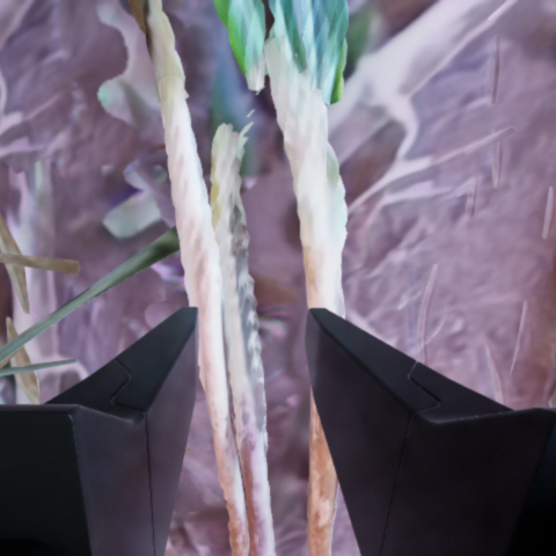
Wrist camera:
Of pixel (283, 5) and pixel (314, 197), which do my fingertips lie closer to?
Answer:
pixel (314, 197)
Are my finger tips less than 20 cm off from the plant stalk located at (218, 402)? Return a boolean.
Answer:
true
What lateral offset separates pixel (301, 141) from the gripper's fingertips? I need it in centimeters. Roughly is fine.
Answer:
3 to the right
Pixel (301, 141): still ahead of the fingertips after they advance 18 cm in the direction they face? Return a boolean.
Answer:
false
